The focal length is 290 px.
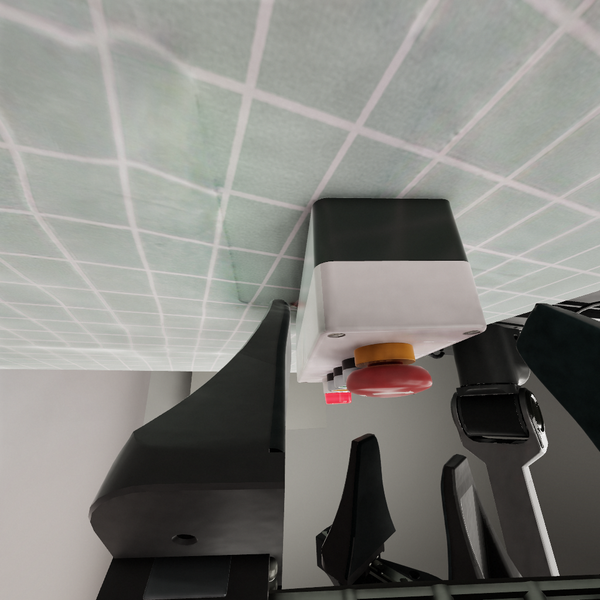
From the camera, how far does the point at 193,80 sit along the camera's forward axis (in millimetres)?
82

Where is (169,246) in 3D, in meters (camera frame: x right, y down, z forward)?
(-0.074, -0.030, 0.161)

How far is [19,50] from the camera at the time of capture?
0.07 metres

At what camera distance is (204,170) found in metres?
0.11

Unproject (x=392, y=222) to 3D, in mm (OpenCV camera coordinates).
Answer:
(40, -34, 124)

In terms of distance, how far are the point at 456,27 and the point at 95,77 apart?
0.10 m

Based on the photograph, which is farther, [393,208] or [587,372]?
[393,208]

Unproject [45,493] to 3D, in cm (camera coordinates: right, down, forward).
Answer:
(-81.3, 62.0, 91.4)

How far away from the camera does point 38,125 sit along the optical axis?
0.09 meters

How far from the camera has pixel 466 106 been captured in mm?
92

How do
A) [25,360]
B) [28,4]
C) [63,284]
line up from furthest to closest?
[25,360] → [63,284] → [28,4]

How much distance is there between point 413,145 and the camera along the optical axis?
10.5cm

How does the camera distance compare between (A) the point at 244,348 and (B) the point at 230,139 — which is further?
(B) the point at 230,139

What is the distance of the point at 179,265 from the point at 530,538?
0.48 meters

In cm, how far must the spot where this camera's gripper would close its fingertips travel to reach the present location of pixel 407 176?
6.1

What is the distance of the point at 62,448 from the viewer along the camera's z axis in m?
1.00

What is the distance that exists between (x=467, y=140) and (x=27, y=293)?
290 millimetres

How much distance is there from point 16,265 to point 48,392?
955 millimetres

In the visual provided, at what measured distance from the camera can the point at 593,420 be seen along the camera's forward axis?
0.09m

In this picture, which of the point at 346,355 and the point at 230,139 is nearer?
the point at 230,139

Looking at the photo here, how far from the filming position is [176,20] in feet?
0.23

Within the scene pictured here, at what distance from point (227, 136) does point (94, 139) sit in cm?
4.6

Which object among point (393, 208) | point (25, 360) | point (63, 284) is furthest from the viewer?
point (25, 360)

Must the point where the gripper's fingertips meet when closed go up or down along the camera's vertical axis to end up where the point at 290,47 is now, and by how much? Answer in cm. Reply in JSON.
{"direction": "up", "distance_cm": 7.5}

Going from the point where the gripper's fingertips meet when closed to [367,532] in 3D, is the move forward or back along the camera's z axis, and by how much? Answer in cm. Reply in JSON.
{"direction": "forward", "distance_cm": 6.5}

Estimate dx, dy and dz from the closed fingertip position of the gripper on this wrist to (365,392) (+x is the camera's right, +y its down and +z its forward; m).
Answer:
(-0.014, 0.031, 0.012)
